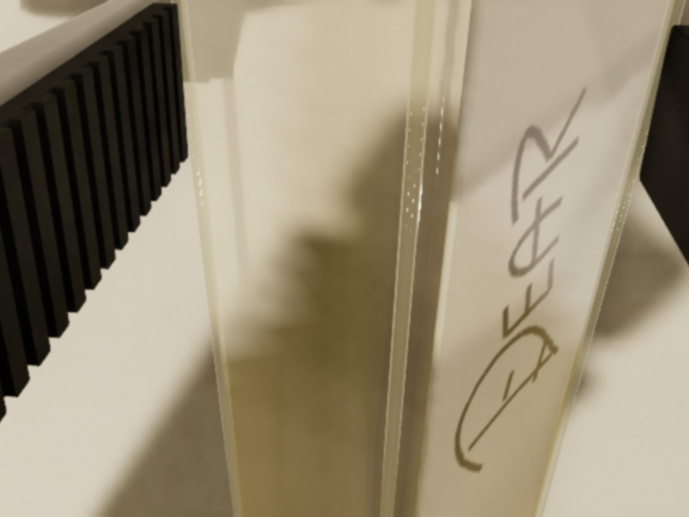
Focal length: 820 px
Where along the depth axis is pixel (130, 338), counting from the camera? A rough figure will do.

Roughly 0.17 m.

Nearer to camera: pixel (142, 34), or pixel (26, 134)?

Pixel (26, 134).

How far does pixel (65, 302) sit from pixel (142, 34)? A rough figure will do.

Roughly 0.03 m.

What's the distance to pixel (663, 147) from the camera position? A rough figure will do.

Roughly 0.10 m.

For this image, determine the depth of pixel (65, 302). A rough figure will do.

Roughly 0.07 m.

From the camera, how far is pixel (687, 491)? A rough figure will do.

Roughly 0.18 m.

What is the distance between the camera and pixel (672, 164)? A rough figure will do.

Roughly 0.09 m.

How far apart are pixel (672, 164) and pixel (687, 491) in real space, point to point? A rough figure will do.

Roughly 0.11 m.

